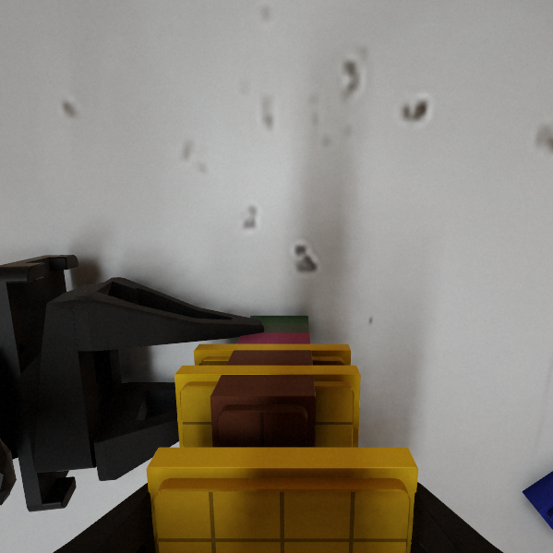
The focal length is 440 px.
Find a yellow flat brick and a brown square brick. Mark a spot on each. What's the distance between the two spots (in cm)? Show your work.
Yellow flat brick: at (218, 507), depth ≈ 10.1 cm
Brown square brick: at (240, 355), depth ≈ 17.2 cm
Difference across the image ≈ 3.0 cm
Depth difference = 17.2 - 10.1 = 7.1 cm
Straight-line distance = sqrt(difference across the image^2 + depth difference^2) = sqrt(3.0^2 + 7.1^2) = 7.7 cm
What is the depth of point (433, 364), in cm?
25.2
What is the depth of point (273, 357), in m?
0.170
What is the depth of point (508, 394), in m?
0.256
